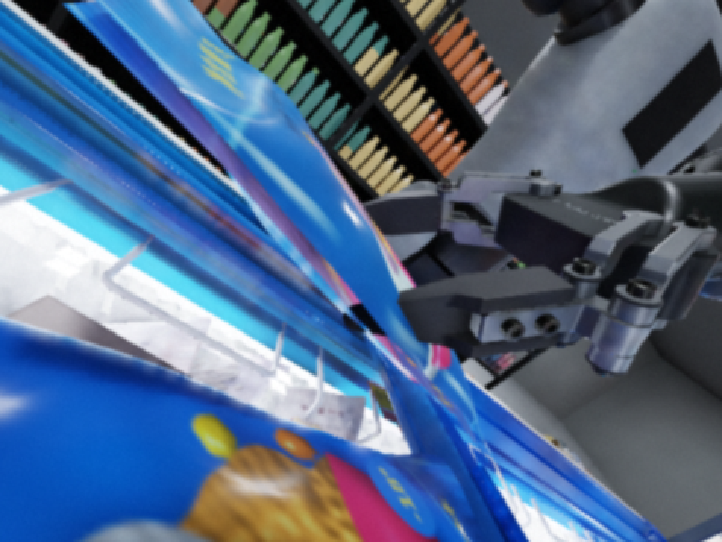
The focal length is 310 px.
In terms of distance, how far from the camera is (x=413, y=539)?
0.225 ft

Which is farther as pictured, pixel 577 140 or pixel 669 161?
pixel 669 161

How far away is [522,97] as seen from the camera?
0.476m

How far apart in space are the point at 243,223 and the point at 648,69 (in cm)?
51.6

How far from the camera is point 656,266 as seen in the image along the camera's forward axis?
0.079 m

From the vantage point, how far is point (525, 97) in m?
0.469

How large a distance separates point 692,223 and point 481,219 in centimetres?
40.1

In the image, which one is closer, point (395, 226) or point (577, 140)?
point (395, 226)

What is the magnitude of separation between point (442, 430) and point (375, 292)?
15.8 cm

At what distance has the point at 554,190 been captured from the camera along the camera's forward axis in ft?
0.495

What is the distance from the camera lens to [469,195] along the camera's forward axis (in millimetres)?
165

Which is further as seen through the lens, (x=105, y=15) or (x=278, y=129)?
(x=278, y=129)

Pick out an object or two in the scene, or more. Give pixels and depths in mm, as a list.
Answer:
- blue ice cream packet [331,214]: 67 mm

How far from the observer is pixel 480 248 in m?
0.497

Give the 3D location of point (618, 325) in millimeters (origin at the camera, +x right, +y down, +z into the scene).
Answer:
(63, 13, 78)

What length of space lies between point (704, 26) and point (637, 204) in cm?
48.1

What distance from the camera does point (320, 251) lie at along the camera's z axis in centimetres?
6.5

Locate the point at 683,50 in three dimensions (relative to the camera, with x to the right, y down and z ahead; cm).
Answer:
(39.6, -27.1, 38.9)
